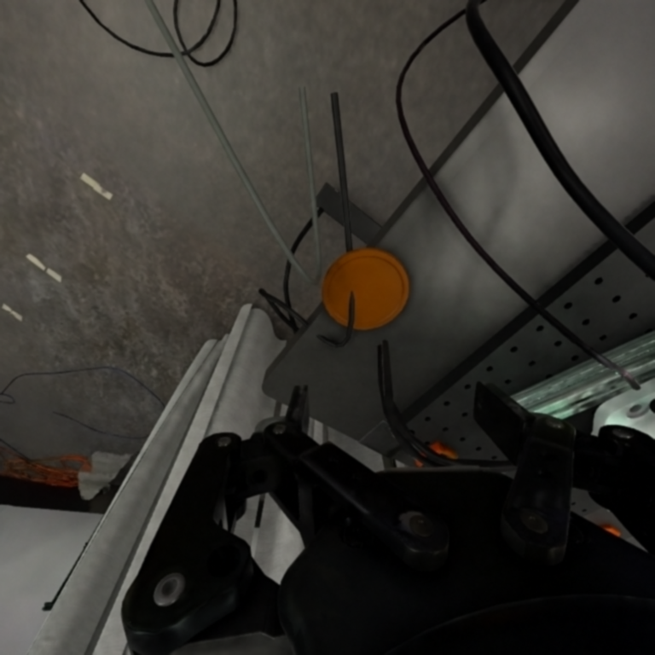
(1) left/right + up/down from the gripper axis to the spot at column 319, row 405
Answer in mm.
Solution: To line the gripper up with the spot at column 319, row 405 in its own frame, it should move 40 mm left and 78 mm down.
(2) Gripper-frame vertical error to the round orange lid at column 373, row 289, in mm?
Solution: The up/down move of the end effector in its own frame that lines it up with the round orange lid at column 373, row 289 is 46 mm up.
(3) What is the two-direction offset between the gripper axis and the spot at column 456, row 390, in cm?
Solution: To center the spot at column 456, row 390 on the tool axis, the gripper moves 8.7 cm right and 4.9 cm down.
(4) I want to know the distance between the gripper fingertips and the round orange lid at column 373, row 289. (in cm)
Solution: The fingertips are 9.5 cm from the round orange lid at column 373, row 289.
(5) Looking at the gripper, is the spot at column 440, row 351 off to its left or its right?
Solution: Right, no doubt.
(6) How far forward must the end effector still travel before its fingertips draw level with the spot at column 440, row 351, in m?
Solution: Still 0.108 m.
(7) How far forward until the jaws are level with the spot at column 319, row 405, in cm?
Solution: Around 12.7 cm forward.
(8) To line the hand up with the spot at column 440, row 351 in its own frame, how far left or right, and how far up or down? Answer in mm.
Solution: To line the gripper up with the spot at column 440, row 351 in its own frame, it should move 71 mm right and 14 mm down.
